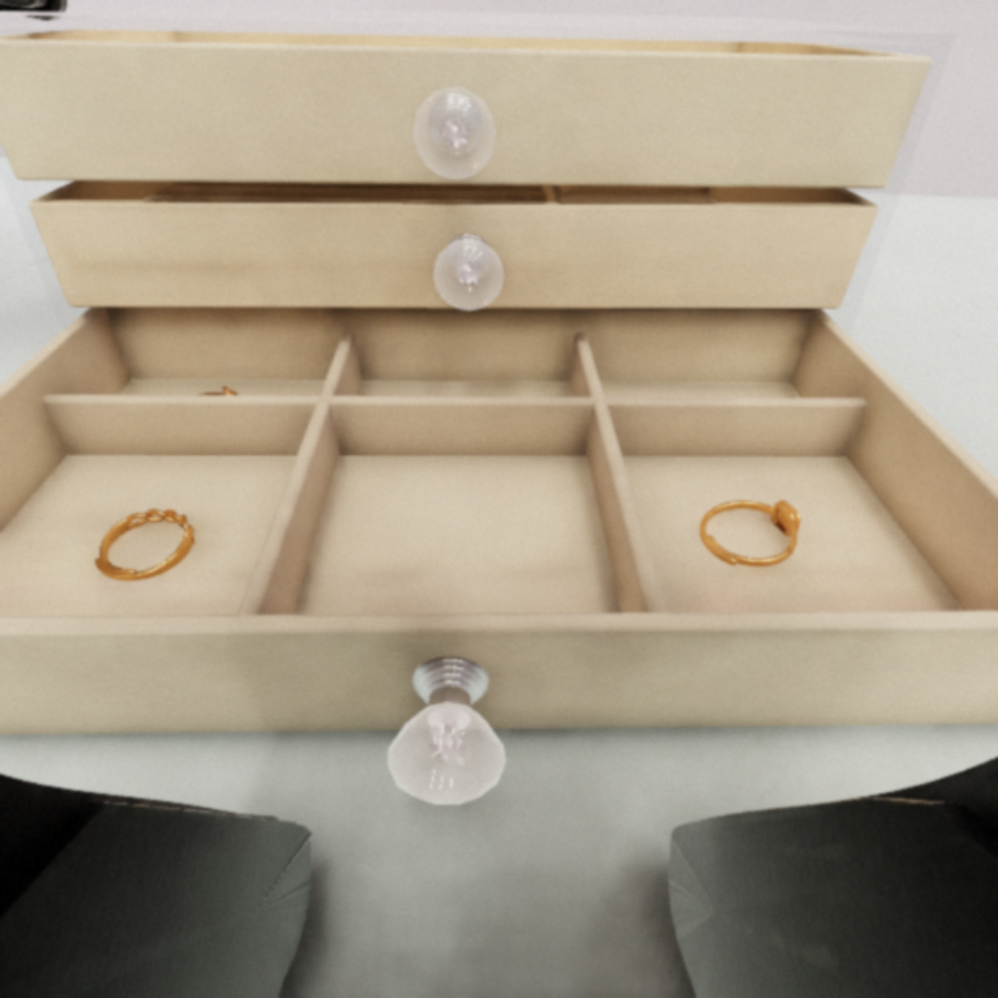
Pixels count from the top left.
With respect to the gripper, is the beige jewelry box located at x=178, y=22 located on the left or on the right? Answer: left
Looking at the image, how far left or right of the fingertips is the spot at pixel x=334, y=604? Answer: left 1.3 in
Before grasping the spot at pixel x=707, y=94, does the gripper need to go left? Write 1 for yes and 0 for no. Answer: 0
how should u move the fingers to reach the spot at pixel x=619, y=136 (side, height, depth) Answer: right 1.3 in, up 4.5 in, forward 4.0 in
Tell me how much farther the gripper must advance to line up with the beige jewelry box located at x=178, y=22. Answer: 3.5 in
